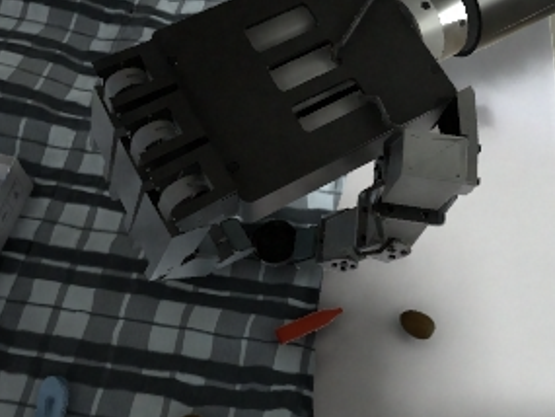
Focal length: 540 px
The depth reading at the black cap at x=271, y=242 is 15.2 inches.
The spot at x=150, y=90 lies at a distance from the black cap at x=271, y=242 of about 6.4 inches.
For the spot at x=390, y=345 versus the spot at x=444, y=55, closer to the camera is the spot at x=444, y=55.
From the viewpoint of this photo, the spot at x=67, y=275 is 14.3 inches away.
